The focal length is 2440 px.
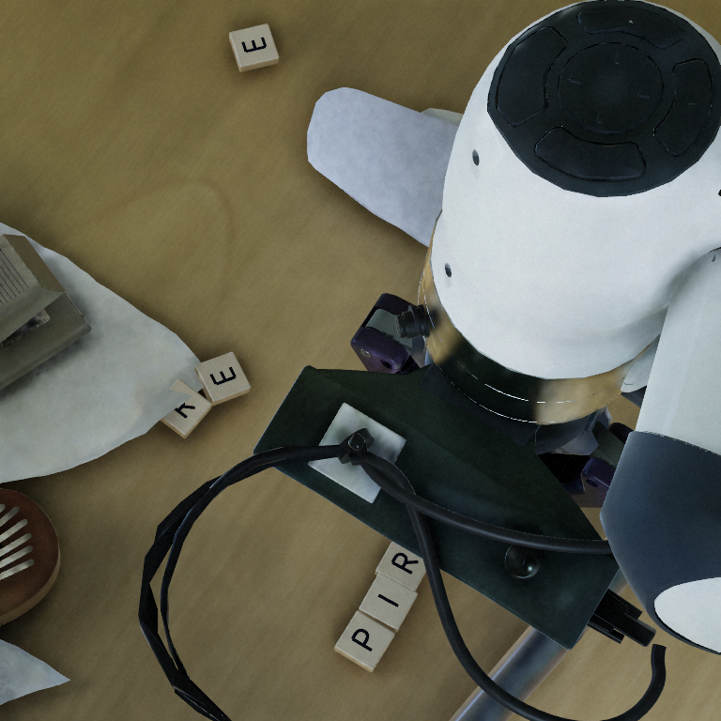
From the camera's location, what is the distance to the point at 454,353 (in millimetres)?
857

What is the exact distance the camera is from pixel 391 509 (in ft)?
2.846

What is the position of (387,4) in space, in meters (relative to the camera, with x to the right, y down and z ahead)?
(0.013, -0.168, 1.150)

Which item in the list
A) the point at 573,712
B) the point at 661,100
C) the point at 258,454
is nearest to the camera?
the point at 661,100

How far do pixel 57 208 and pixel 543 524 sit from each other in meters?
0.337

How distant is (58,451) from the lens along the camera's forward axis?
1.048 meters

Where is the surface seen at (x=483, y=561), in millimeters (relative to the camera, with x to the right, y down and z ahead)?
(43, 71, 862)

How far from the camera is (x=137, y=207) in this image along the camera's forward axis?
110.3 centimetres

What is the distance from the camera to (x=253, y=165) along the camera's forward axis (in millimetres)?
1114

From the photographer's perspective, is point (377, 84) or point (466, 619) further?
point (377, 84)

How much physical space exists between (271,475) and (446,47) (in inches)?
8.97

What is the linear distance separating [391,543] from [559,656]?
0.089m

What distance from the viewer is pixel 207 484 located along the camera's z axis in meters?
0.857

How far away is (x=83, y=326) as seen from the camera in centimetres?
106.9

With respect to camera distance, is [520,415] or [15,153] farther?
[15,153]

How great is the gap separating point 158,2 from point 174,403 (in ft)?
0.670

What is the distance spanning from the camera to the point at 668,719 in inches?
40.69

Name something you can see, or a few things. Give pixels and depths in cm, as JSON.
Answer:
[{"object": "letter tile", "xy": [360, 648], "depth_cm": 102.9}]
